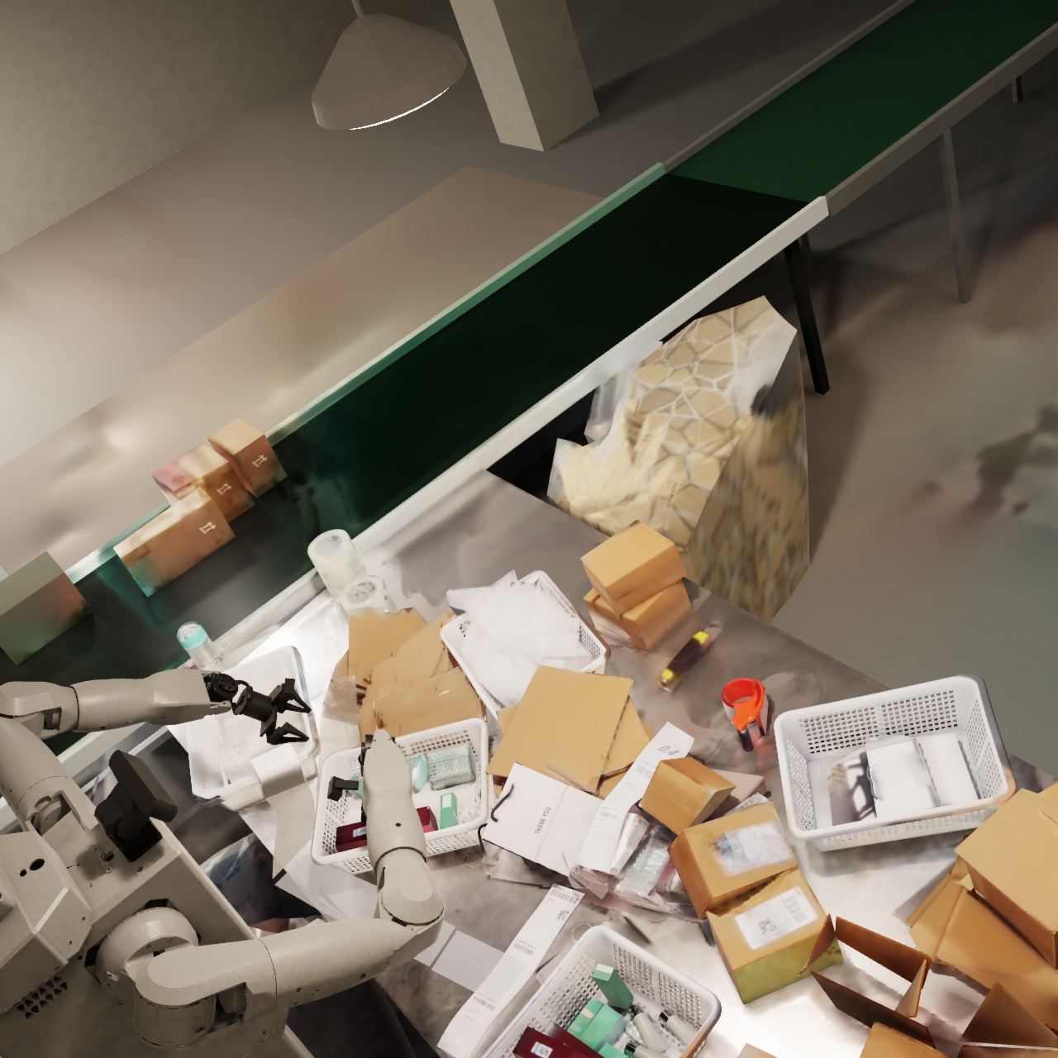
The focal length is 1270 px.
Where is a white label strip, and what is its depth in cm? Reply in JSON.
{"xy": [606, 817], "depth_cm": 251.7}
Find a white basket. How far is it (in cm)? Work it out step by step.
Location: (803, 807)
Opposite edges: (782, 790), (1003, 743)
Span in pixels = sqrt((1003 - 782)^2 + (790 - 743)^2) = 226 px
Real span: about 41.5 cm
Distance = focal length * real span / span in pixels = 1270 * 41.5 / 226 = 233.2 cm
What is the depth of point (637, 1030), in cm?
230.1
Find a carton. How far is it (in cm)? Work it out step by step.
Location: (161, 555)
Opposite edges: (130, 572), (219, 510)
Span in pixels = sqrt((219 - 130)^2 + (572 - 510)^2) = 108 px
Real span: about 32.0 cm
Distance = focal length * real span / span in pixels = 1270 * 32.0 / 108 = 376.3 cm
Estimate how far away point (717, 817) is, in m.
2.530
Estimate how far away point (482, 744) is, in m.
2.809
